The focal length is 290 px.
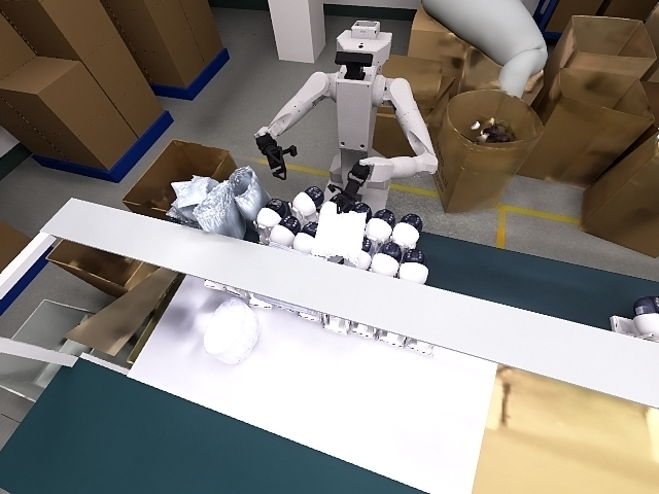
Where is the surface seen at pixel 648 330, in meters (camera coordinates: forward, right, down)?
(1.036, 1.123, 0.296)

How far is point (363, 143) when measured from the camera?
1.743 meters

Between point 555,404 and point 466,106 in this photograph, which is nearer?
point 555,404

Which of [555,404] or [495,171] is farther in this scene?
[495,171]

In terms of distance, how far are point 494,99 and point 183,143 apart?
228.0 centimetres

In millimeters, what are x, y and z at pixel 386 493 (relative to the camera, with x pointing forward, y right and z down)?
(961, 187, 806)

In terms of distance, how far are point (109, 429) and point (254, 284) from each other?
33.65 inches

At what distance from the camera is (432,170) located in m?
1.489

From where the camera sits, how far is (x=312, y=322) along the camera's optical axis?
4.130 ft

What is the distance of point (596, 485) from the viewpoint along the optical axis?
36.89 inches

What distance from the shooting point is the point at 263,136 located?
1.334 metres

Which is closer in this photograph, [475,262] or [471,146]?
[475,262]

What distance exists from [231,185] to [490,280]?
1.244m

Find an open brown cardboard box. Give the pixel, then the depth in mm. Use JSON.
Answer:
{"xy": [470, 163], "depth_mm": 1995}

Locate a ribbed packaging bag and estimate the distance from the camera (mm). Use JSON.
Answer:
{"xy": [330, 227], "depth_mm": 1265}

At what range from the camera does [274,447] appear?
1044 millimetres

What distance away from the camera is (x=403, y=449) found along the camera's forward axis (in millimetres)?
1011

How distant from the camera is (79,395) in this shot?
1.170 meters

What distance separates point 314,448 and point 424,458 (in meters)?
0.376
